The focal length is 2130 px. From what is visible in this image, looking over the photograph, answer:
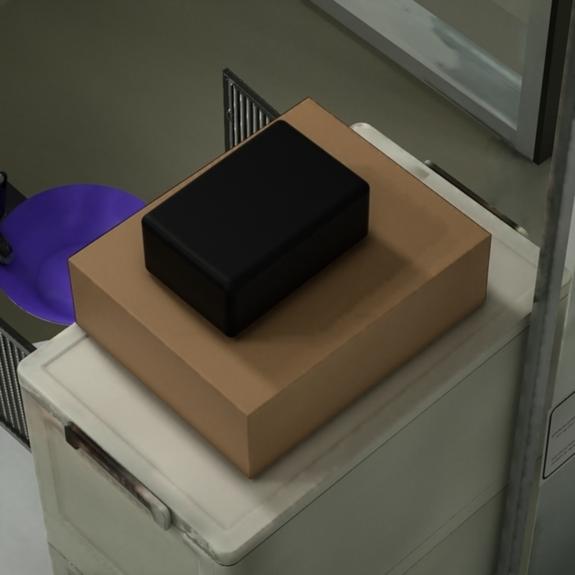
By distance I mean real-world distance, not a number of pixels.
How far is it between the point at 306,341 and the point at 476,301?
0.219m

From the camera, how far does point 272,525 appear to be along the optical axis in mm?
1900

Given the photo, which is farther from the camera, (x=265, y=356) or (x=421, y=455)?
(x=421, y=455)

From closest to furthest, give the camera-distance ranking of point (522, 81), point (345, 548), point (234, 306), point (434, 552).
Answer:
1. point (234, 306)
2. point (345, 548)
3. point (434, 552)
4. point (522, 81)

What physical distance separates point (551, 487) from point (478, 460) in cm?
93.3

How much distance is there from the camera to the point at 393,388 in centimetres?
199.3

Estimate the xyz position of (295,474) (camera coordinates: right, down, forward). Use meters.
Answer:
(0.007, 0.169, 1.932)

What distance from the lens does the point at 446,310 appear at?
6.593ft

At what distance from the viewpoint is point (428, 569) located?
2.240 metres

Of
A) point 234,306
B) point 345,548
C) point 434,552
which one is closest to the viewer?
point 234,306

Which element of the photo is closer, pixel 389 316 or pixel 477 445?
pixel 389 316

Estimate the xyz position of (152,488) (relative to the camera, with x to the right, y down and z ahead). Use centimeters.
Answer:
(-12.2, 18.1, 192.1)

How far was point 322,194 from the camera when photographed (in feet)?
6.289

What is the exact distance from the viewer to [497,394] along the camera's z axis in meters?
2.105

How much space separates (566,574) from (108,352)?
1.496 meters

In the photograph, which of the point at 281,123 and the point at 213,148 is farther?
the point at 213,148

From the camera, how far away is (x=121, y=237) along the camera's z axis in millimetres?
1985

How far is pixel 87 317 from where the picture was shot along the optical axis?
2.012 metres

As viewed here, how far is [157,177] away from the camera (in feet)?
14.021

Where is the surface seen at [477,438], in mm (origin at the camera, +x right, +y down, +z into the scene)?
(190, 151, 2132)

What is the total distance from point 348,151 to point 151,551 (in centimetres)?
42.6

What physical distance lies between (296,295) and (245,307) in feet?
0.236

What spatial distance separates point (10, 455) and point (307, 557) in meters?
1.029
